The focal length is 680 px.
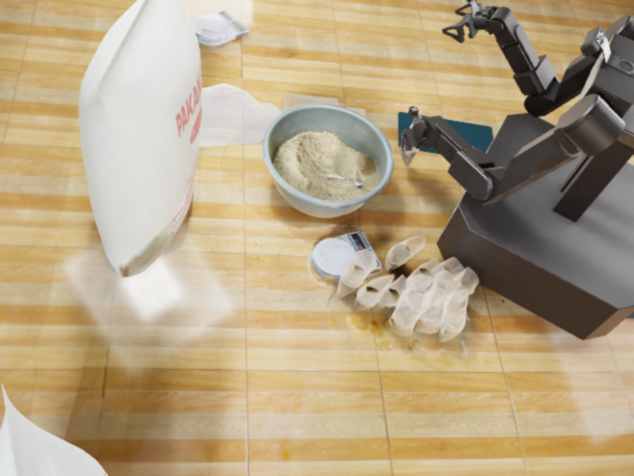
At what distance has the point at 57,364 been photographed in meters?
1.853

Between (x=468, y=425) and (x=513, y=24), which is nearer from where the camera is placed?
(x=468, y=425)

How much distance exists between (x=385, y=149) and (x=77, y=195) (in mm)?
1007

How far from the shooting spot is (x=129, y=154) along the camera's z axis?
1684 mm

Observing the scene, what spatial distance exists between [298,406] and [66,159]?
3.623 ft

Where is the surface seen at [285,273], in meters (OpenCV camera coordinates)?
(-0.098, 0.110, 2.142)

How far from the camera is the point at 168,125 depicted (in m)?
1.698

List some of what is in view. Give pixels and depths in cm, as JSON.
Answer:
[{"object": "filled translucent bag", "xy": [407, 315], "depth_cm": 197.7}, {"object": "blue-grey plastic basin", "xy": [333, 117], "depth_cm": 237.0}, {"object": "white feed sack", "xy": [131, 86], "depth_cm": 156.4}]

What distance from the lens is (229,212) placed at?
87.87 inches

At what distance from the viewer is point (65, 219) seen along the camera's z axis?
2.108 metres

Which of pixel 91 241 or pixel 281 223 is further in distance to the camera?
pixel 281 223

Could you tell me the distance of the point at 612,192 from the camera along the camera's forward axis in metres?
2.240

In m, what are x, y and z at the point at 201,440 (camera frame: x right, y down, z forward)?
(-0.305, 0.535, 1.808)

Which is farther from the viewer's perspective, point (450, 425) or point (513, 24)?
point (513, 24)

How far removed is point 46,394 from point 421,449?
102.5cm

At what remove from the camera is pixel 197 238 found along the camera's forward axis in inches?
84.85

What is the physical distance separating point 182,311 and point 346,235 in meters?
0.585

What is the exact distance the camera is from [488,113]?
8.937 feet
